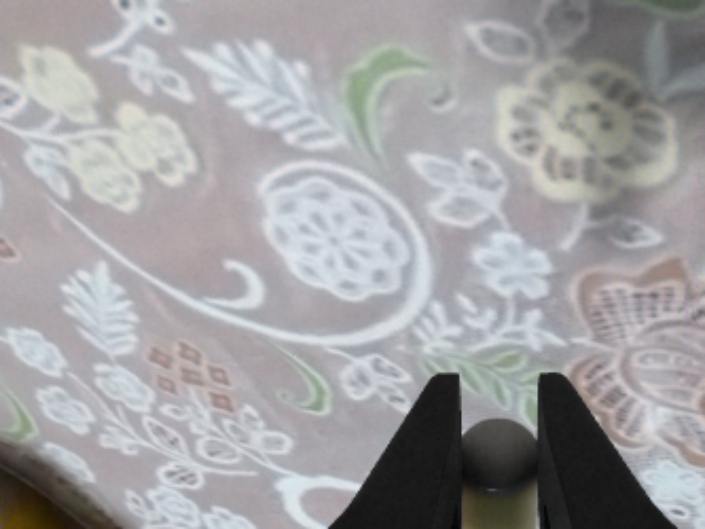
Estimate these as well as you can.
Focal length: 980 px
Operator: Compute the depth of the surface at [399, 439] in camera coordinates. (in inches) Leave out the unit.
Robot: 4
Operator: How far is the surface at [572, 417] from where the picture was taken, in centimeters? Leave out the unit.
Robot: 10
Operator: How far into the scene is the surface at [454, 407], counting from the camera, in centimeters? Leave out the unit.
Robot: 10
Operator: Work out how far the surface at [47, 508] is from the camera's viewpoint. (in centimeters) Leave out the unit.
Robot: 38
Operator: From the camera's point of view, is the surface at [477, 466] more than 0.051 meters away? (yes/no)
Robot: Yes.
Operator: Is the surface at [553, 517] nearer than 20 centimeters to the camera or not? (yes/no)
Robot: Yes.
